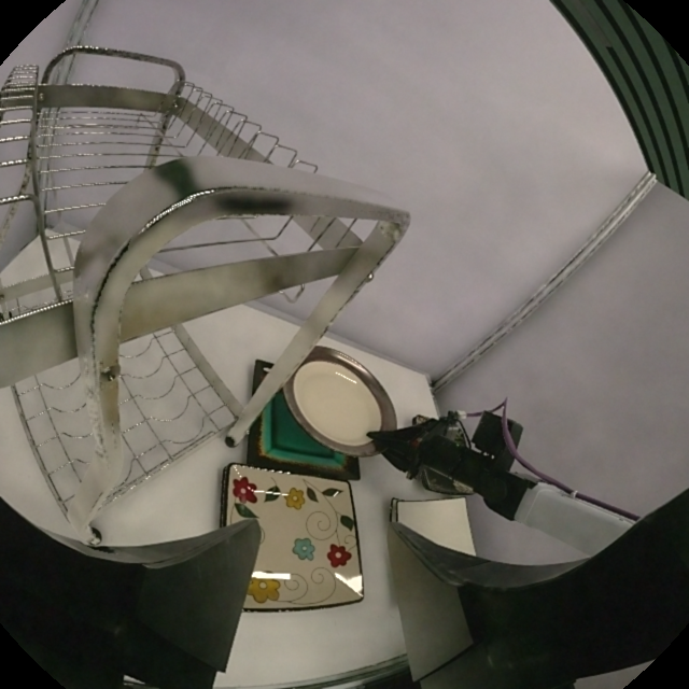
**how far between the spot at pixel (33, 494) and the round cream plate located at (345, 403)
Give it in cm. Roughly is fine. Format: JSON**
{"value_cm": 51}

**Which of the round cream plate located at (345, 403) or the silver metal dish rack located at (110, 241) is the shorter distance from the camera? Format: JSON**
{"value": "silver metal dish rack"}

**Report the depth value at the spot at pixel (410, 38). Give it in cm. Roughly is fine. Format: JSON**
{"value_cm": 31}

